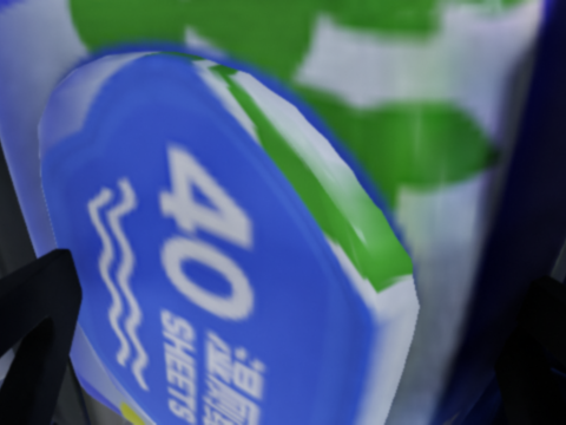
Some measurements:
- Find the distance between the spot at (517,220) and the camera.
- 80 mm
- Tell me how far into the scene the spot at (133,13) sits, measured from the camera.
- 76 mm
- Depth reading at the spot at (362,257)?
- 71 mm
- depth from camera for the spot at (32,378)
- 100 mm
